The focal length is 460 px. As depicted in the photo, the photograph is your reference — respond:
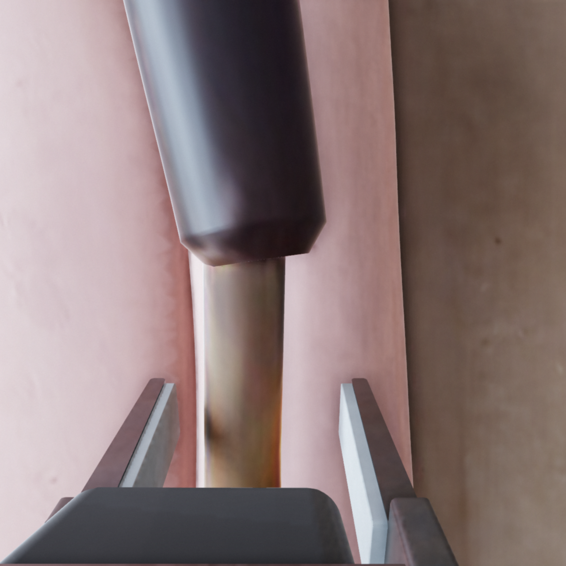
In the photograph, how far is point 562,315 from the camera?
0.614ft

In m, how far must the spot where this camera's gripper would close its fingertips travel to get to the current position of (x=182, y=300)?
0.051

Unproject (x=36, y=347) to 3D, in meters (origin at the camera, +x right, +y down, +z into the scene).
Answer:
(-0.083, 0.022, 0.155)

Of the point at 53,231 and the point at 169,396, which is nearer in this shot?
the point at 169,396

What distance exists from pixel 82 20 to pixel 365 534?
181 millimetres

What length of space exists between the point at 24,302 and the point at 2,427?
42mm

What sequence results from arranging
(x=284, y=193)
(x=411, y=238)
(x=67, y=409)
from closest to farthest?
(x=284, y=193), (x=67, y=409), (x=411, y=238)

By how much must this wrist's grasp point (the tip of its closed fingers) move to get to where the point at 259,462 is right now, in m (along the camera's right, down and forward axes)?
(0.001, 0.011, -0.012)

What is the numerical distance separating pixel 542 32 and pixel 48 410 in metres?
0.241

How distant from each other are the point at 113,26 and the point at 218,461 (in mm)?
151

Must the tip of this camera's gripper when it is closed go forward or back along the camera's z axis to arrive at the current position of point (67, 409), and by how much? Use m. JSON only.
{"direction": "forward", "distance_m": 0.021}

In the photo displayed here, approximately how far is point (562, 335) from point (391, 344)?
0.080 m

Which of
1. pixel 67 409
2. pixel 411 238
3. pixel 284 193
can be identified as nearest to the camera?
pixel 284 193

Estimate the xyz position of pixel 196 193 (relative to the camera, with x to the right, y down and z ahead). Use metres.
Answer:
(-0.021, -0.022, 0.112)

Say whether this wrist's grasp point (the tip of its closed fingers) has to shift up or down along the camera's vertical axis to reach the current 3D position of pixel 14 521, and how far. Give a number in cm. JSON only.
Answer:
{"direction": "down", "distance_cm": 4.3}

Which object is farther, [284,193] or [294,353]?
[294,353]

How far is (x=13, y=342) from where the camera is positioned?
155 mm

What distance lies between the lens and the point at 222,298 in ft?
0.396

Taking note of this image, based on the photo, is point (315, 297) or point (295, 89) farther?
point (315, 297)

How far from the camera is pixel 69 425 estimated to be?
15.4cm

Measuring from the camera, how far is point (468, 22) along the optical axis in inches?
7.56

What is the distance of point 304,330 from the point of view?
15.7 centimetres

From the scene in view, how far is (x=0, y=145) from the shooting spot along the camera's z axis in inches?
6.21

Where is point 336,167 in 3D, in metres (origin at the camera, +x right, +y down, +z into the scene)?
(0.019, -0.040, 0.160)

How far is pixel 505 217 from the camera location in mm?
189

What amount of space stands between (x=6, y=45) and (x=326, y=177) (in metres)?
0.120

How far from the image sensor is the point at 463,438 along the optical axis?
0.184 meters
